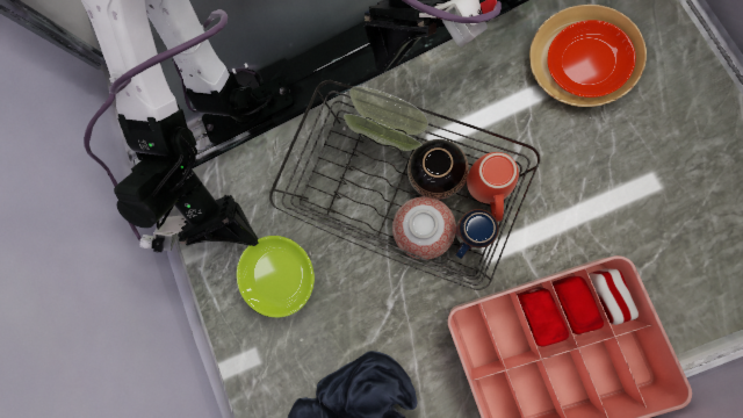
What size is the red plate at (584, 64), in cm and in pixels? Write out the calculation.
Actual size ≈ 15.3 cm
Edge pixels: (552, 78), (630, 39)
Size in pixels = √((630 - 552)² + (78 - 39)²) = 87 px
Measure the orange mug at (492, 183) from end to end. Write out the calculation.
Actual size ≈ 8.0 cm
Edge pixels: (467, 173), (511, 191)
Size in pixels = √((511 - 467)² + (191 - 173)²) = 48 px
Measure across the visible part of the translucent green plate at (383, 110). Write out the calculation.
Actual size ≈ 14.1 cm
Edge pixels: (350, 95), (428, 126)
Size in pixels = √((428 - 350)² + (126 - 95)²) = 84 px
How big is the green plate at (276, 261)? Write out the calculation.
Actual size ≈ 15.1 cm
Edge pixels: (275, 235), (275, 316)
Size in pixels = 316 - 235 = 81 px
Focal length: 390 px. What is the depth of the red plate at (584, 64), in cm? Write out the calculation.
Distance from the camera = focal length · actual size / size in pixels = 390 · 15.3 / 87 = 68.6 cm
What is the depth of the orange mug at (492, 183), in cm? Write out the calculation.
Distance from the camera = focal length · actual size / size in pixels = 390 · 8.0 / 48 = 65.0 cm
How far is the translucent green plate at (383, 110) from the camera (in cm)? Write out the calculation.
Distance from the camera = focal length · actual size / size in pixels = 390 · 14.1 / 84 = 65.5 cm
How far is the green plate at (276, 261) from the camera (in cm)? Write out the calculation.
Distance from the camera = focal length · actual size / size in pixels = 390 · 15.1 / 81 = 72.7 cm
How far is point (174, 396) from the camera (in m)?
0.705
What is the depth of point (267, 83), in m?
0.826
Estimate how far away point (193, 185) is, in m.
0.630
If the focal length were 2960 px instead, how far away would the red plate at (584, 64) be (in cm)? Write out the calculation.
Distance from the camera = focal length · actual size / size in pixels = 2960 · 15.3 / 87 = 520.6 cm
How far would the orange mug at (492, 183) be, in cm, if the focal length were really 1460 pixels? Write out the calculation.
Distance from the camera = focal length · actual size / size in pixels = 1460 · 8.0 / 48 = 243.3 cm
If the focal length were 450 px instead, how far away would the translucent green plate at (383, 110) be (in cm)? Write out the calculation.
Distance from the camera = focal length · actual size / size in pixels = 450 · 14.1 / 84 = 75.5 cm
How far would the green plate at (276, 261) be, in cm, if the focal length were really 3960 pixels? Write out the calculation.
Distance from the camera = focal length · actual size / size in pixels = 3960 · 15.1 / 81 = 738.2 cm
